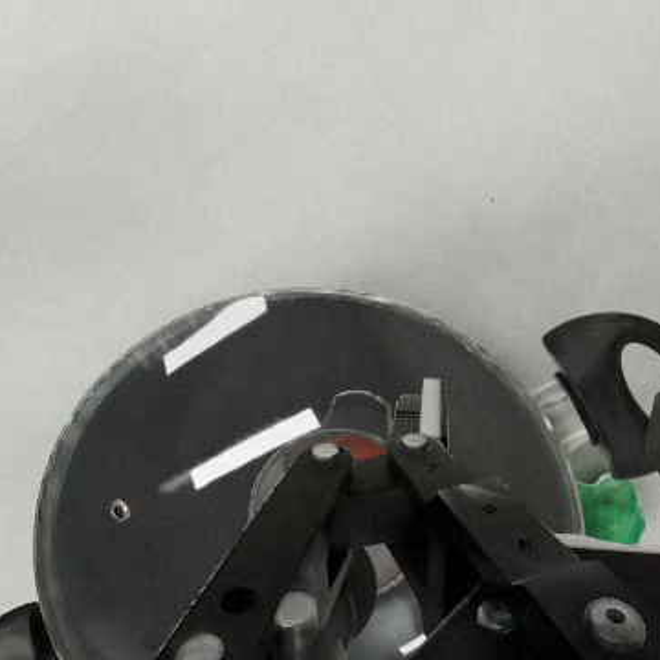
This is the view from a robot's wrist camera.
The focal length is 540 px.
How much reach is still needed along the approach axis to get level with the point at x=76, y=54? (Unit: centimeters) 20.1 centimeters
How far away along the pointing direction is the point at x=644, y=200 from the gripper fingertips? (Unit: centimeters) 20.1 centimeters
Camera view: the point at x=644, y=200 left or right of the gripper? right
